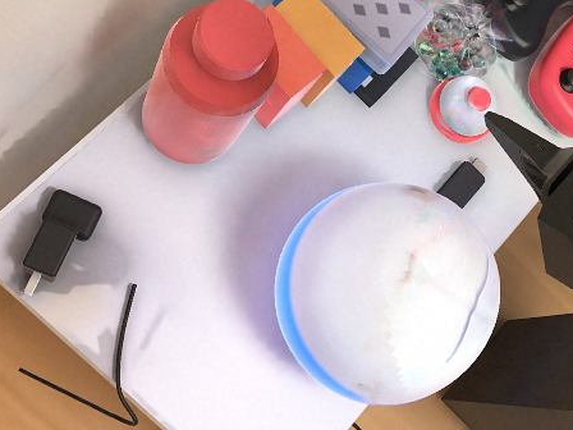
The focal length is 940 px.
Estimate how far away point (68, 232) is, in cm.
70.4
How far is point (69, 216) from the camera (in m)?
0.721
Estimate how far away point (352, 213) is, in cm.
69.3
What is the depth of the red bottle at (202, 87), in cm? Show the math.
Physical size ~ 7.5 cm
Edges: (157, 62), (253, 116)
Apparent size = sqrt((253 - 157)**2 + (116 - 62)**2) = 110 px
Depth = focal length * physical size / apparent size = 940 * 7.5 / 110 = 64.1 cm
